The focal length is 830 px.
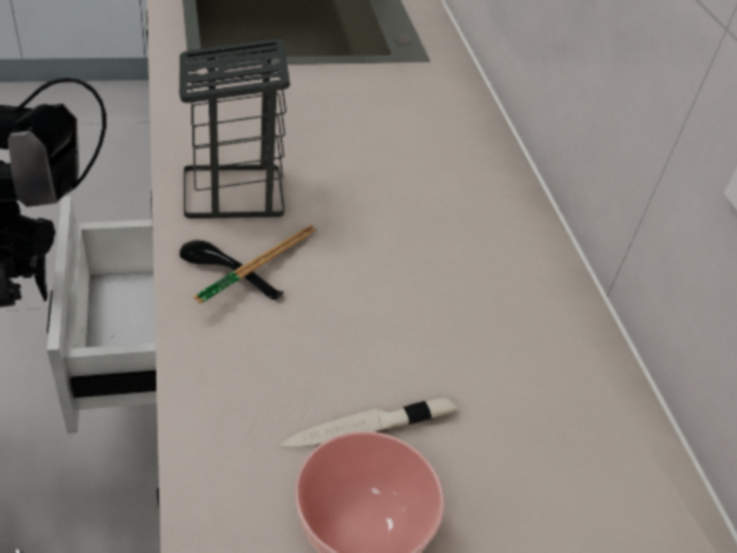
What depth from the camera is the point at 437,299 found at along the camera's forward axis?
1.094 metres

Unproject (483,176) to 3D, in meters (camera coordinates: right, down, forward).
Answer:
(0.178, -0.155, 1.298)

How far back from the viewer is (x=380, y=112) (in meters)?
1.395

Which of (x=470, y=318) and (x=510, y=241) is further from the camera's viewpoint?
(x=510, y=241)

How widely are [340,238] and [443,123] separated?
348 mm

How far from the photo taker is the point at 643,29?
1004 millimetres

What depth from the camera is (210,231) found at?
1139mm

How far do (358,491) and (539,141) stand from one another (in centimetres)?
67.8

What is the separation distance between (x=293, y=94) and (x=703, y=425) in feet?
2.726

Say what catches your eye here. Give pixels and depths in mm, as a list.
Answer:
- pink bowl [349, 505]: 853 mm
- dark grey dish rack [253, 87]: 1023 mm
- wooden chopsticks [249, 267]: 1064 mm
- white knife [361, 419]: 934 mm
- black spoon [209, 252]: 1077 mm

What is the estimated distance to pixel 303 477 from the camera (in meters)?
0.804

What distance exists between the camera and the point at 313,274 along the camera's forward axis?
3.614ft

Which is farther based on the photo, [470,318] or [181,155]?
[181,155]

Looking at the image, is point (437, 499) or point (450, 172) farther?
point (450, 172)

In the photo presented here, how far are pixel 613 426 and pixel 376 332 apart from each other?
11.79 inches

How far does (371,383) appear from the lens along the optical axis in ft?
3.220

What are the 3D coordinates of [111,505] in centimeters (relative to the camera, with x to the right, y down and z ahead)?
(-52.8, 47.0, 169.7)

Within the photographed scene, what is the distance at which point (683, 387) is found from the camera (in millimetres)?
968
